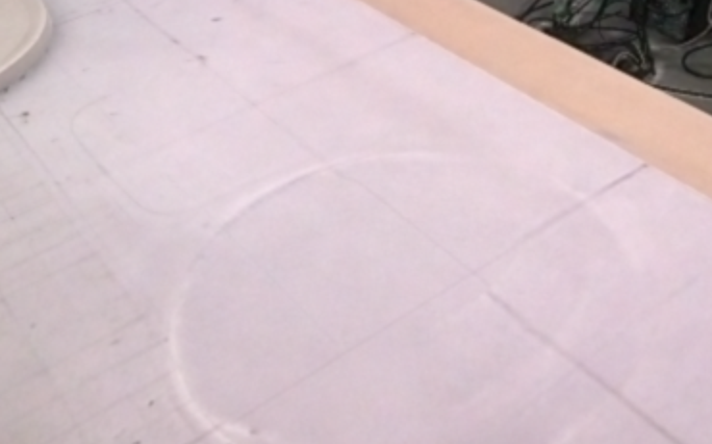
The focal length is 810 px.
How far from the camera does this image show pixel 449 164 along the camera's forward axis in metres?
0.45

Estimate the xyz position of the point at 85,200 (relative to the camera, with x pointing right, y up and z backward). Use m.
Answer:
(-0.148, 0.011, -0.456)

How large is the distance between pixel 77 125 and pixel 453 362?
29.7 cm

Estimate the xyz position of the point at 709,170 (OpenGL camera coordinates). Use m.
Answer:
(0.202, 0.029, -0.457)

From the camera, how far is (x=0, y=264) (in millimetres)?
423

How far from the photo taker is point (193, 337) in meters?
0.37

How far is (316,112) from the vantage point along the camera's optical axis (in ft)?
1.65

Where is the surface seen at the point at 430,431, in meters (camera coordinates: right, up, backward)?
(0.030, -0.084, -0.321)

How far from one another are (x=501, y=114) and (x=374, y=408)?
221mm

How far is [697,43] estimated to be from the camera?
1713mm

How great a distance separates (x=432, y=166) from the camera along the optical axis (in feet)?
1.48

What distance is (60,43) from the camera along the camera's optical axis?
0.60 metres

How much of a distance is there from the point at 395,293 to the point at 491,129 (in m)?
0.14

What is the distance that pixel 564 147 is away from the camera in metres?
0.45

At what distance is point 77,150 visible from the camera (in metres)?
0.49

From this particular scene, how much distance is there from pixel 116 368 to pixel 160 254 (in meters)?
0.07
